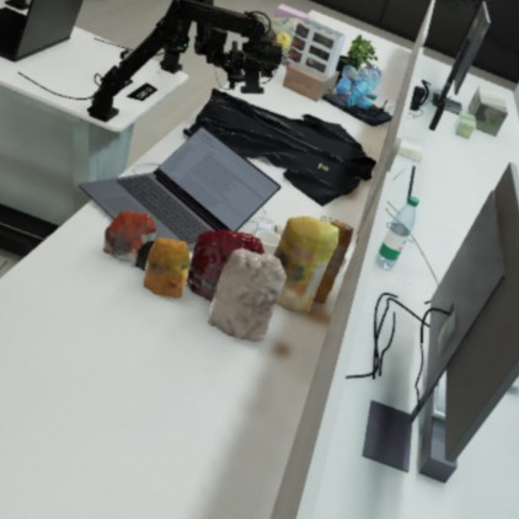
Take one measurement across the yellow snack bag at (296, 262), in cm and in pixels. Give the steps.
Physical span ≈ 12.6 cm
Edges: (274, 253), (323, 273)
Span in pixels = √((323 - 274)² + (273 - 253)²) = 53 px
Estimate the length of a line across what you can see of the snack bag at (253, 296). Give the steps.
Physical span ≈ 13.6 cm
Edges: (217, 283), (276, 304)
Span in pixels = √((276 - 217)² + (304 - 283)²) = 63 px
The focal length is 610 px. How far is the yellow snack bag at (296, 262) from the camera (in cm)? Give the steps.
Depth = focal length × physical span / span in pixels = 610 × 12.6 / 53 = 145.0 cm
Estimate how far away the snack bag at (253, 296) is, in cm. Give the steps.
Depth = focal length × physical span / span in pixels = 610 × 13.6 / 63 = 131.7 cm
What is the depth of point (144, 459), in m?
1.073
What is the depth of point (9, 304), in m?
1.245
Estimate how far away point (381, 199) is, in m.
1.348
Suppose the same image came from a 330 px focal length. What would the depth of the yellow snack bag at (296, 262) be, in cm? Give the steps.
Depth = focal length × physical span / span in pixels = 330 × 12.6 / 53 = 78.5 cm
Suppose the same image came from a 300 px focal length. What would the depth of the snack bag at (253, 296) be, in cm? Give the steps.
Depth = focal length × physical span / span in pixels = 300 × 13.6 / 63 = 64.8 cm
